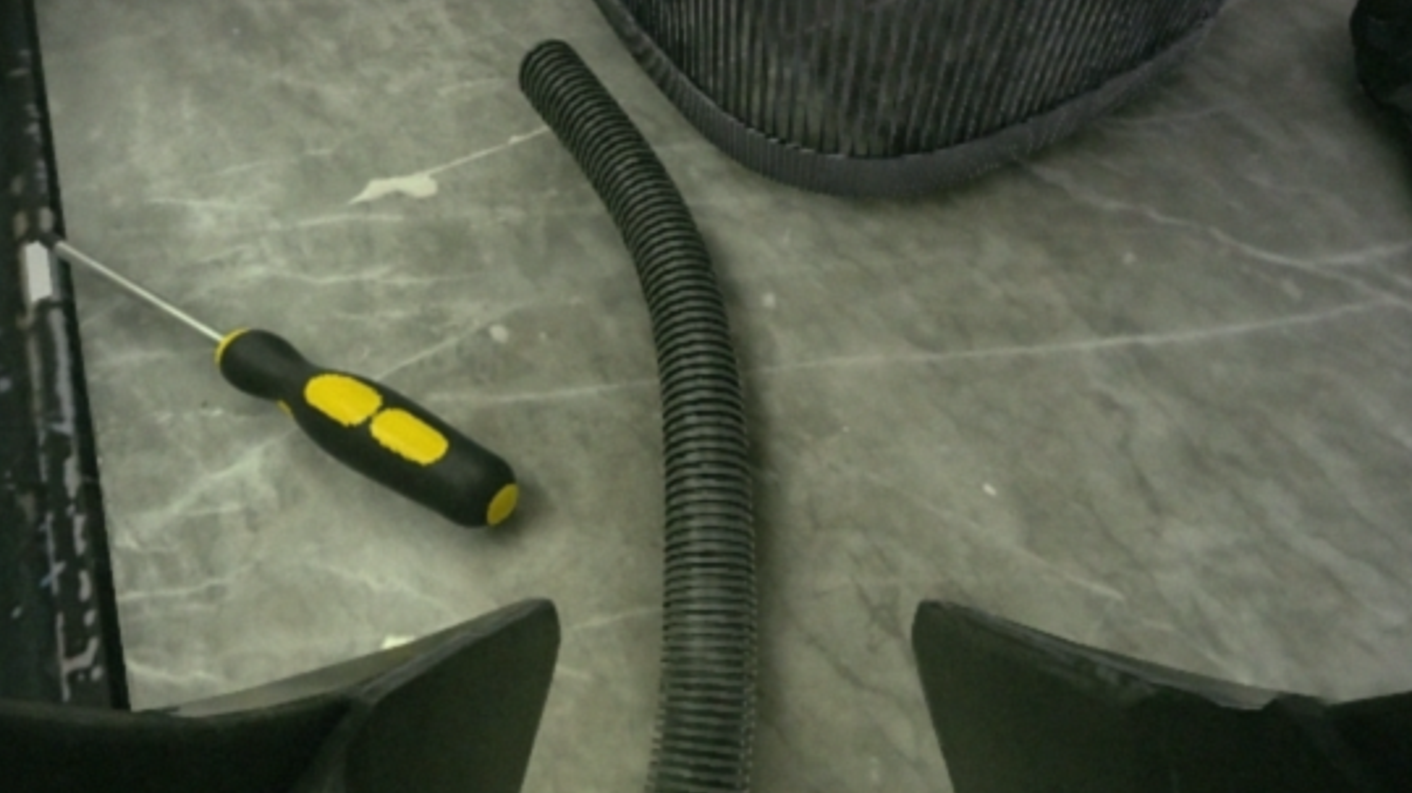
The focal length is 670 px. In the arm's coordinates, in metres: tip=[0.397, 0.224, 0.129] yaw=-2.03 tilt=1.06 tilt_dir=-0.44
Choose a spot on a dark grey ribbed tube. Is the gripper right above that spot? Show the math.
Dark grey ribbed tube: at (703, 482)
Where the gripper would land: (740, 628)
Gap right in the picture ≈ -0.010 m
Gap up in the picture ≈ 0.039 m
Picture right, in the arm's axes = (cos(yaw), sin(yaw)) = (cos(-2.03), sin(-2.03)) = (-0.443, -0.896)
Picture up, in the arm's axes = (-sin(yaw), cos(yaw)) = (0.896, -0.443)
Move = gap right × picture right + gap up × picture up = -0.010 × (-0.443, -0.896) + 0.039 × (0.896, -0.443) = (0.039, -0.008) m
Target = tip + move = (0.397, 0.224) + (0.039, -0.008) = (0.436, 0.216) m
Distance to move = √(0.039² + (-0.008)²) = 0.040 m
Lined up (within 0.02 m)? 0.040 ≥ 0.02, so no
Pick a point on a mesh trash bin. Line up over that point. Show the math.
Mesh trash bin: at (1148, 53)
Where the gripper would land: (740, 628)
Gap right in the picture ≈ 0.157 m
Gap up in the picture ≈ 0.214 m
Picture right, in the arm's axes = (cos(yaw), sin(yaw)) = (cos(-2.03), sin(-2.03)) = (-0.443, -0.896)
Picture up, in the arm's axes = (-sin(yaw), cos(yaw)) = (0.896, -0.443)
Move = gap right × picture right + gap up × picture up = 0.157 × (-0.443, -0.896) + 0.214 × (0.896, -0.443) = (0.122, -0.235) m
Target = tip + move = (0.397, 0.224) + (0.122, -0.235) = (0.519, -0.011) m
Distance to move = √(0.122² + (-0.235)²) = 0.265 m
Lined up to begin with (within 0.02 m)? 0.265 ≥ 0.02, so no
